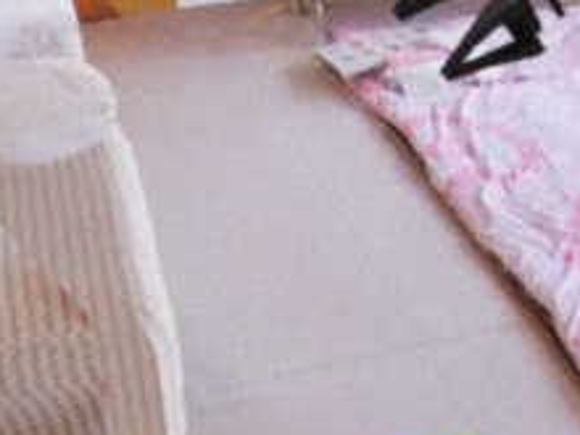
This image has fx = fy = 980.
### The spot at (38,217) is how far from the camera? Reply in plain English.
The spot at (38,217) has a depth from the camera of 1.6 metres.

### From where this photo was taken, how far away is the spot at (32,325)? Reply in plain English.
The camera sees the spot at (32,325) at a depth of 1.4 metres.

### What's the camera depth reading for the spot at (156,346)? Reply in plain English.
The estimated depth of the spot at (156,346) from the camera is 1.4 metres.

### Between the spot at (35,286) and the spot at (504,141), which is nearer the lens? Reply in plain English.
Of the spot at (504,141) and the spot at (35,286), the lower depth value goes to the spot at (35,286).

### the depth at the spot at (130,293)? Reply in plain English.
Along the camera's viewing axis, the spot at (130,293) is 1.4 metres out.

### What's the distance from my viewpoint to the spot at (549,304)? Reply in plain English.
The depth of the spot at (549,304) is 2.0 metres.

